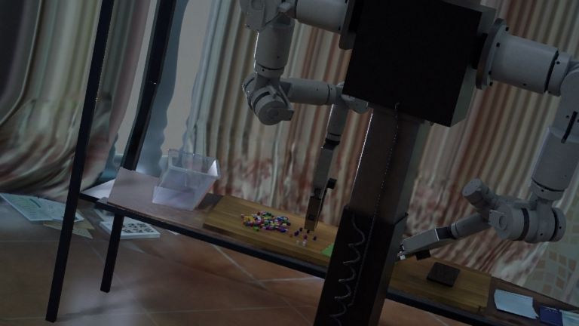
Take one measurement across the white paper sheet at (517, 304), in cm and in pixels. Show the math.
Real span ~ 11.8 cm
Edge pixels: (494, 298), (532, 308)
Span in the image = sqrt((532 - 494)**2 + (308 - 298)**2) = 39 px
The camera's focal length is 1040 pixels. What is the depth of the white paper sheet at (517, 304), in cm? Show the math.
Distance from the camera = focal length * real span / span in the image = 1040 * 11.8 / 39 = 314.7 cm
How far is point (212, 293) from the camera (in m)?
3.864
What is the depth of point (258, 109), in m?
2.858
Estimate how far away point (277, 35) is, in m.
2.760
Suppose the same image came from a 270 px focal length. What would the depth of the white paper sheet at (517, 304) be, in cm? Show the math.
Distance from the camera = focal length * real span / span in the image = 270 * 11.8 / 39 = 81.7 cm
